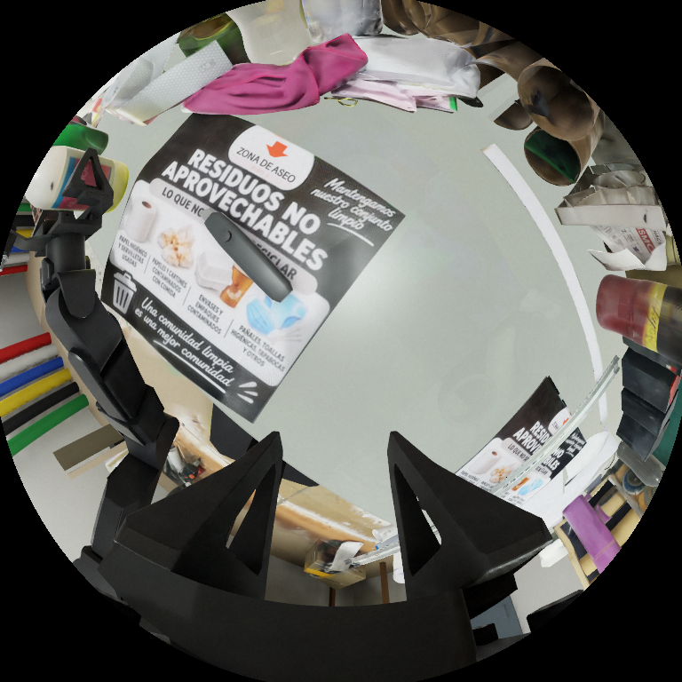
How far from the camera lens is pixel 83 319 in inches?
5.95

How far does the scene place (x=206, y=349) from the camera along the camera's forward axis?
25.6cm

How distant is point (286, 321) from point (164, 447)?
1.230 feet

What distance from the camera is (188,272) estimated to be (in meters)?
0.230

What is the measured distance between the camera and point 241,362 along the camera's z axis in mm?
261

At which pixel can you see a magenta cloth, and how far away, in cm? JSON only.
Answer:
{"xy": [281, 86], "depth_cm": 14.3}

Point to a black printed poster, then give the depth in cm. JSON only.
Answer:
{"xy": [233, 356], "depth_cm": 25.9}

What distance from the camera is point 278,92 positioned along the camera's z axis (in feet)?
0.488

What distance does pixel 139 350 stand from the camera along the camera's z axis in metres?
1.124

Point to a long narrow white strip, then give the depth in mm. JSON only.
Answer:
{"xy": [582, 307], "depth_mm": 227}

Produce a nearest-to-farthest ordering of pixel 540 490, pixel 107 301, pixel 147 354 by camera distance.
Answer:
pixel 107 301
pixel 540 490
pixel 147 354

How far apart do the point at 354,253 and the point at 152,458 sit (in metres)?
0.489

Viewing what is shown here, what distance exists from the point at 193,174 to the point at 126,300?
0.629 feet

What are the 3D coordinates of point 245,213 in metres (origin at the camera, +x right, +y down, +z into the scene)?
(-0.099, -0.132, 0.212)

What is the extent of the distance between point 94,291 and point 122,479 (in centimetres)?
34.9

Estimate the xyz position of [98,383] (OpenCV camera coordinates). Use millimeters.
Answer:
(-289, 50, 178)

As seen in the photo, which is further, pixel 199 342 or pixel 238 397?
pixel 238 397

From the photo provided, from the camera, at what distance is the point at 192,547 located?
0.094 feet

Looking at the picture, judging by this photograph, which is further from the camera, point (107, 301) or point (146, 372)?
point (146, 372)

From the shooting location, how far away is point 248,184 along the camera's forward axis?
0.661ft
